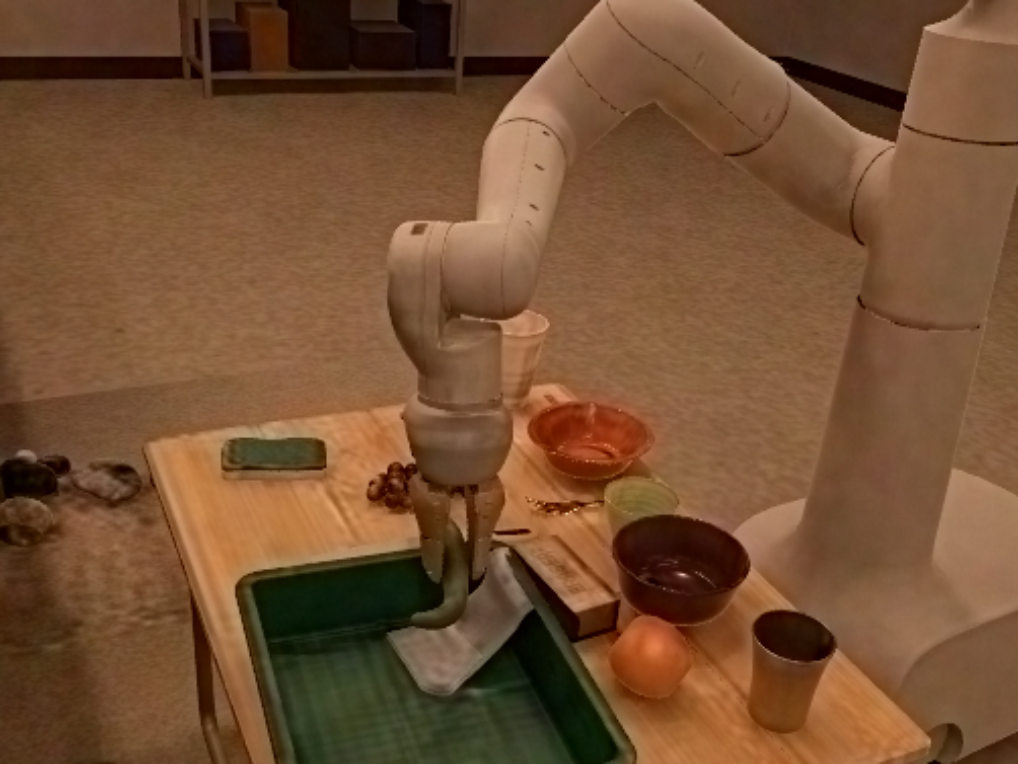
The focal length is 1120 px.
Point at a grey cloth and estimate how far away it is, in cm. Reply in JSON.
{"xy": [489, 608], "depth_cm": 110.5}
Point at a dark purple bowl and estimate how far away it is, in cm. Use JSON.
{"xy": [664, 574], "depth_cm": 123.2}
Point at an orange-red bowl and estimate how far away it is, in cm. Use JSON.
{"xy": [617, 444], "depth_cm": 148.0}
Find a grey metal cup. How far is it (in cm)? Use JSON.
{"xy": [777, 677], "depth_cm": 100.4}
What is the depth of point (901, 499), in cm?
141.8
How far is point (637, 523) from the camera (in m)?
1.219
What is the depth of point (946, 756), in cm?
157.3
